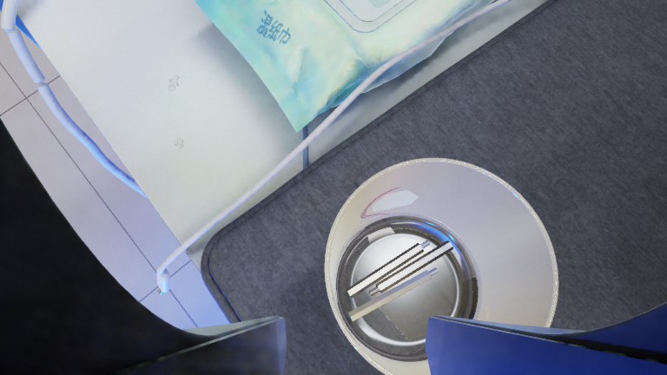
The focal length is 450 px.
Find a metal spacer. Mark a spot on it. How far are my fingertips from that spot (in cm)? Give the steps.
Where the fingertips would meet: pixel (356, 330), depth ≈ 12.2 cm
Metal spacer: pixel (395, 266), depth ≈ 22.9 cm
Forward = object depth - fingertip depth = 22.9 - 12.2 = 10.7 cm
Right of the fingertips ≈ 2.6 cm
Down from the fingertips ≈ 0.1 cm
Straight-line distance = sqrt(forward^2 + right^2 + down^2) = sqrt(10.7^2 + 2.6^2 + 0.1^2) = 11.0 cm
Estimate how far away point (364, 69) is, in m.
0.256
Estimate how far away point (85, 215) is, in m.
1.026
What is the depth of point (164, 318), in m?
0.961
